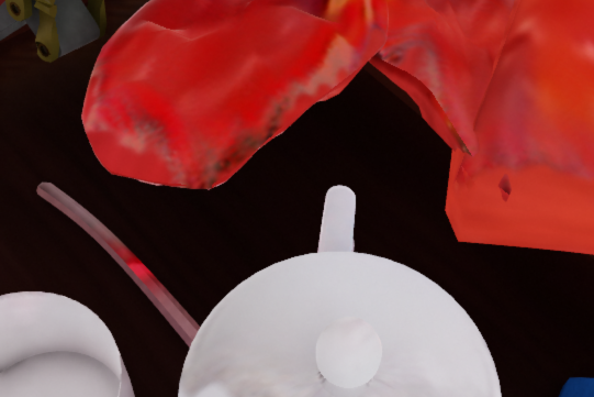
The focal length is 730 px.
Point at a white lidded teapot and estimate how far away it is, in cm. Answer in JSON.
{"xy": [335, 223], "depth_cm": 24.7}
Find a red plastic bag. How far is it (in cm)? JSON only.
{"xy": [273, 28], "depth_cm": 30.4}
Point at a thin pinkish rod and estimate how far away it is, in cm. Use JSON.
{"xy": [178, 321], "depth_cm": 31.5}
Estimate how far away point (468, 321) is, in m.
0.22
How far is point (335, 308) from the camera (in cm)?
20.6
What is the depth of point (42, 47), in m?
0.31
